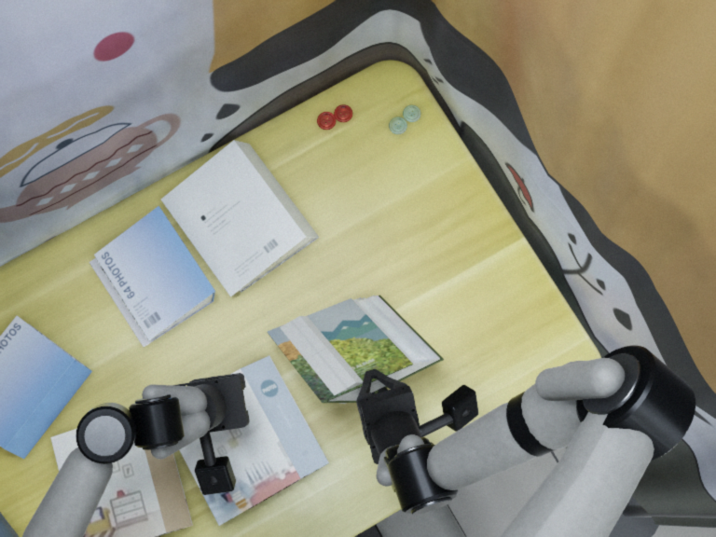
### Need to know how much deeper the white album near column 242, row 195 is than the point at column 97, row 16.
(A) 9 cm
(B) 30 cm
(C) 17 cm
(D) 55 cm
D

### How far does the camera sit from the point at column 658, row 490?
(A) 179 cm
(B) 300 cm
A

### please estimate depth for the blue album near column 176, row 293
(A) 151 cm
(B) 86 cm
A

### how far is the blue album near column 176, row 293 from the green landscape album near column 381, row 334 in real life
(A) 7 cm
(B) 31 cm
(C) 3 cm
(D) 15 cm
B

### Distance of the green landscape album near column 381, row 334 from the lens?
(A) 74 cm
(B) 143 cm
B

### is the camera less than 91 cm away from the point at column 156, row 144
(A) No
(B) Yes
A

### Does the gap between the lens and the point at column 467, row 262 exceed 80 cm?
(A) No
(B) Yes
B

### What's the depth to the point at column 321, row 130?
(A) 1499 cm
(B) 161 cm
(C) 712 cm
(D) 338 cm
B

